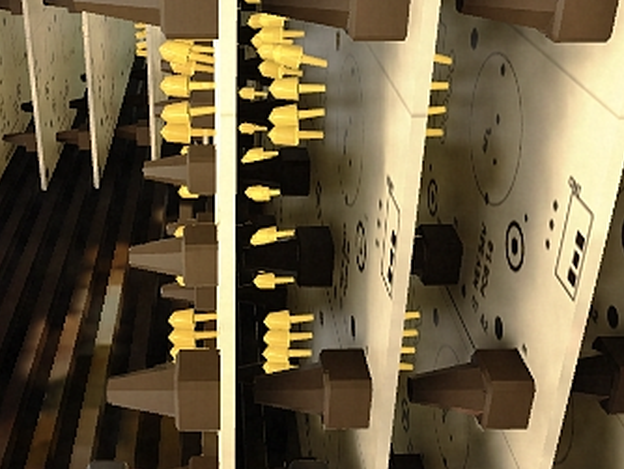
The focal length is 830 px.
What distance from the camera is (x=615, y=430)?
5.13 inches

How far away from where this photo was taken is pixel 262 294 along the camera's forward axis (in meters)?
0.223

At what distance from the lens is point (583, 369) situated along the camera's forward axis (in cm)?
11.8

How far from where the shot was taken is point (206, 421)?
0.107 metres

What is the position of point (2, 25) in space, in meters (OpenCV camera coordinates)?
(-0.121, -0.082, 0.311)

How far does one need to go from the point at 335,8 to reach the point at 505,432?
2.68 inches

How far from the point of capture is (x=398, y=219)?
0.092 meters

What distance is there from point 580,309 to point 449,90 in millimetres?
58

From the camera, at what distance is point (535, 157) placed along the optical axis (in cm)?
10.9

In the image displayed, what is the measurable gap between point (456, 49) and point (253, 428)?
0.105 m

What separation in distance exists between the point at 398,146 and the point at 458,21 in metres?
0.057

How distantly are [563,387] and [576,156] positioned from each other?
28 mm

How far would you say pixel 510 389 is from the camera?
11.0 cm

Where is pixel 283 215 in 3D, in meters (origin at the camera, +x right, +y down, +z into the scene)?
(-0.008, -0.005, 0.231)

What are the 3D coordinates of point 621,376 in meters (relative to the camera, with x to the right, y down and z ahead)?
(0.040, 0.018, 0.116)

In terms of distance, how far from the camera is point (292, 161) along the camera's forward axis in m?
0.167

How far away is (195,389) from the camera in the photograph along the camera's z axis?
0.343ft

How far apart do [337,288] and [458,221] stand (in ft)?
0.078
